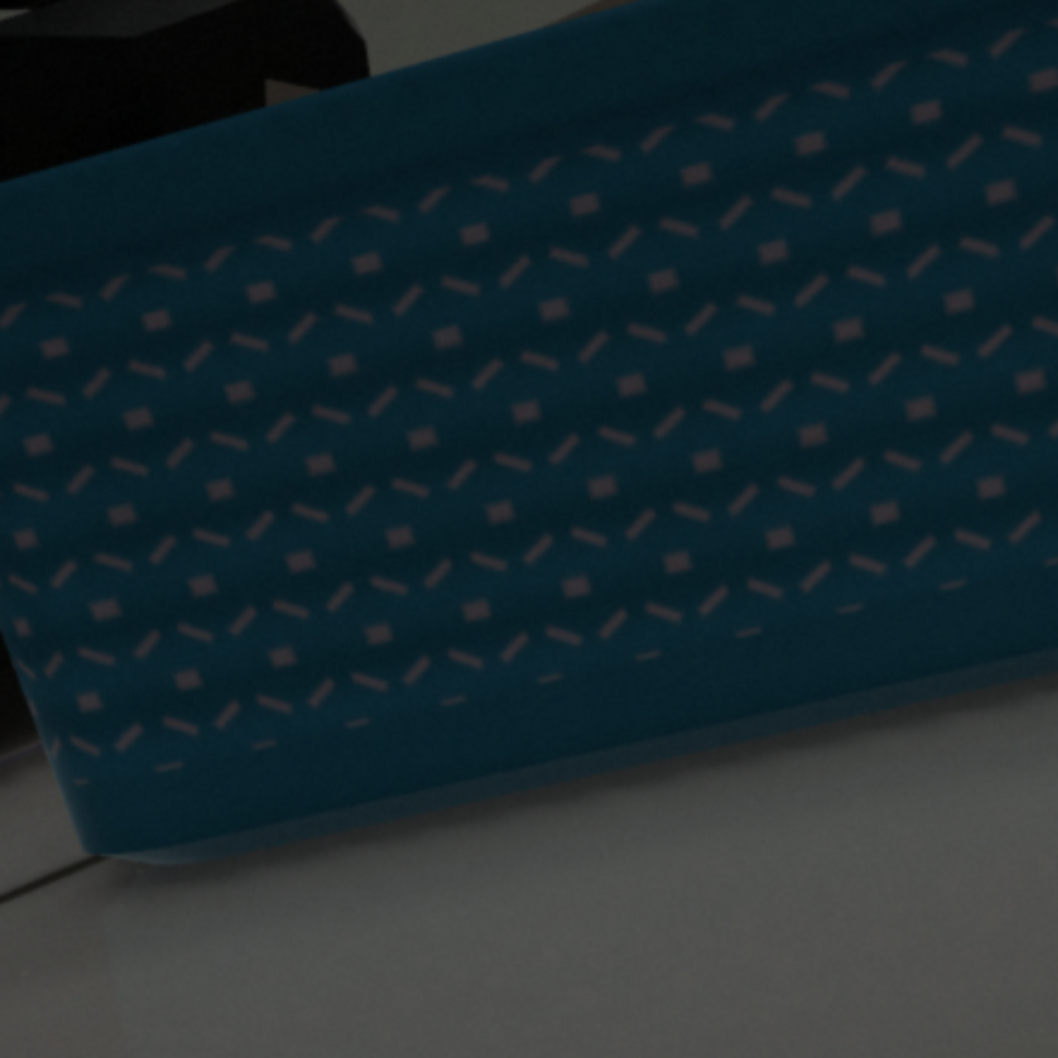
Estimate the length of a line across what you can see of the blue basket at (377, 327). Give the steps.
Real size ~ 6.7 cm
Edges: (544, 26), (749, 741)
Size in pixels = sqrt((749 - 544)**2 + (741 - 26)**2) = 744 px
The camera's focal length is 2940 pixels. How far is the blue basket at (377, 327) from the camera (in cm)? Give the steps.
Depth = focal length * real size / size in pixels = 2940 * 6.7 / 744 = 26.5 cm
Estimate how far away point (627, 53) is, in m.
0.260
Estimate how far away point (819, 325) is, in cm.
26.3
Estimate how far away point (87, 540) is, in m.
0.280
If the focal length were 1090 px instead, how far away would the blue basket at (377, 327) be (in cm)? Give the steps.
Depth = focal length * real size / size in pixels = 1090 * 6.7 / 744 = 9.8 cm
